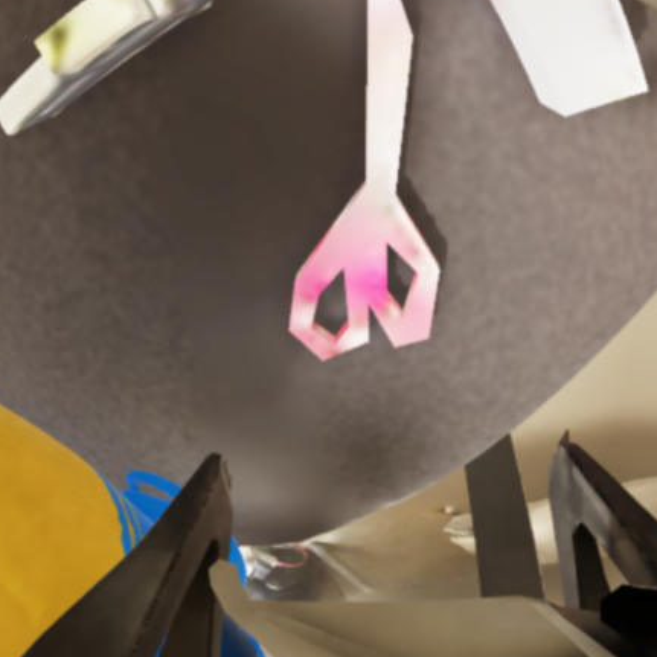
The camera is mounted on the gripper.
1. I'm wondering how far the pink handled scissors at (378, 205) is from the spot at (354, 215). (in cm) No need to be exact. Say it as you would aloud.
One centimetre.
2. How far does the spot at (354, 215) lie from the point of view of this shot? (in cm) No need to be exact. Say it as you would aloud.
Sixteen centimetres.
3. How far away does the pink handled scissors at (378, 205) sit from the point where this was shot? (in cm) No need to be exact. Say it as you would aloud.
Fifteen centimetres.
